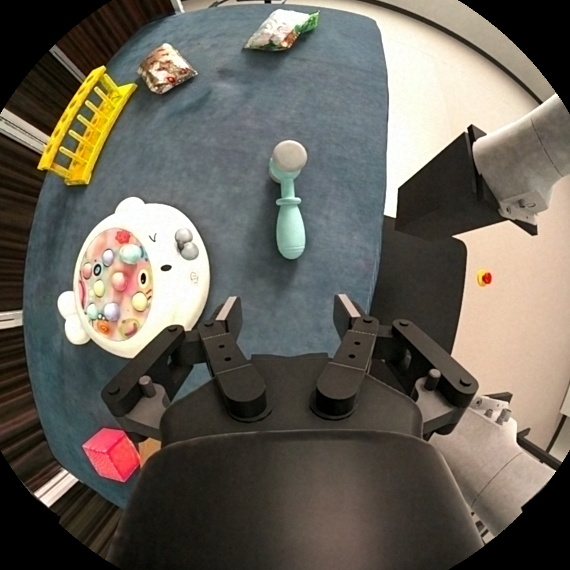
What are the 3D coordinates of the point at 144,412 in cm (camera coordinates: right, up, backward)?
(-4.9, -4.5, -6.1)

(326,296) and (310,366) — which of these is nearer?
(310,366)

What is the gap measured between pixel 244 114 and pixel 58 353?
54.5 cm

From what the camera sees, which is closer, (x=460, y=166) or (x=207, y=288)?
(x=207, y=288)

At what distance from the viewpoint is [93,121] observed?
257 mm

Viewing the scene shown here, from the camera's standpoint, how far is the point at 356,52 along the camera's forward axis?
265mm

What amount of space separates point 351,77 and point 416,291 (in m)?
0.771

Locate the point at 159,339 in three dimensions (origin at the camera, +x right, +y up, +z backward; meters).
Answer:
(-0.059, -0.026, -0.094)

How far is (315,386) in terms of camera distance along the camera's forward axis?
0.229 ft

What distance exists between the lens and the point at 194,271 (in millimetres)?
242

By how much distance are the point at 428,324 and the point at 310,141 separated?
84.7 cm

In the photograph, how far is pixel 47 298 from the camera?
27.3 cm

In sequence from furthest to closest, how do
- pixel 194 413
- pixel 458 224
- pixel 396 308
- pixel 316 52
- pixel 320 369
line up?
pixel 396 308 → pixel 458 224 → pixel 316 52 → pixel 320 369 → pixel 194 413

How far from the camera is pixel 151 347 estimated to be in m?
0.087

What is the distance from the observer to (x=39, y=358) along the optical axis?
0.274 meters

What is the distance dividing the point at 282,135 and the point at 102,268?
0.298 m

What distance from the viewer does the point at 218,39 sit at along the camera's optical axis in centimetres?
26.6
